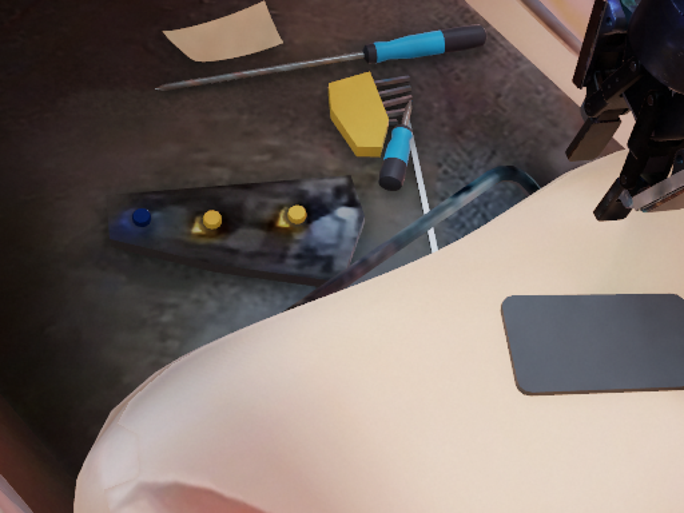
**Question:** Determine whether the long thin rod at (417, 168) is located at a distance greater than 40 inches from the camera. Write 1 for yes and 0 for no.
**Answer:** 1

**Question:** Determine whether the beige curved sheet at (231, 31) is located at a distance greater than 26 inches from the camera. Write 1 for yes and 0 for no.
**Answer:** 1

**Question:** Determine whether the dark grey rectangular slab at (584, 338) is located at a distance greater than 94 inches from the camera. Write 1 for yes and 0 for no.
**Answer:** 0

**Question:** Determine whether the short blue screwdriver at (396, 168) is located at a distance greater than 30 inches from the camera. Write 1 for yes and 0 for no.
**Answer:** 1

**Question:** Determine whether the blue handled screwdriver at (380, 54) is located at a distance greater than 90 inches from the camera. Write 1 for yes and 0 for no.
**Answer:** 0

